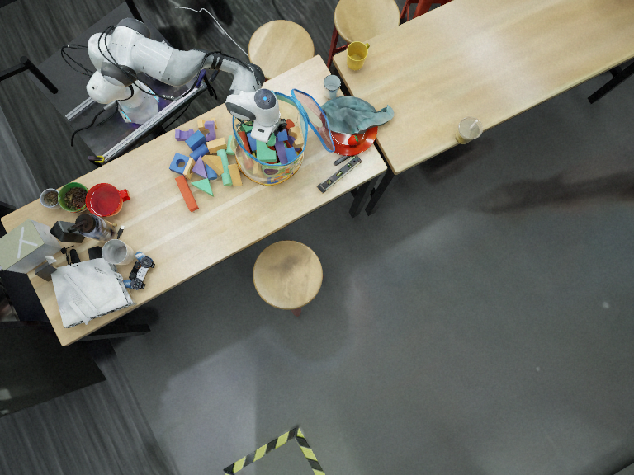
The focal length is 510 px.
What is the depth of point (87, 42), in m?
2.322
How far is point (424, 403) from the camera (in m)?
3.037
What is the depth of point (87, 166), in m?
3.256
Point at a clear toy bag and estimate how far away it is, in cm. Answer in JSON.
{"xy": [291, 110], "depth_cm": 205.7}
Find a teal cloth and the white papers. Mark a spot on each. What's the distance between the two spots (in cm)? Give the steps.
Teal cloth: at (347, 114), depth ≈ 217.5 cm
White papers: at (73, 291), depth ≈ 201.8 cm
Gap across the image ≈ 130.9 cm
Depth gap = 217.5 - 201.8 = 15.7 cm
Total distance = √(gap across the image² + depth gap²) = √(130.9² + 15.7²) = 131.8 cm
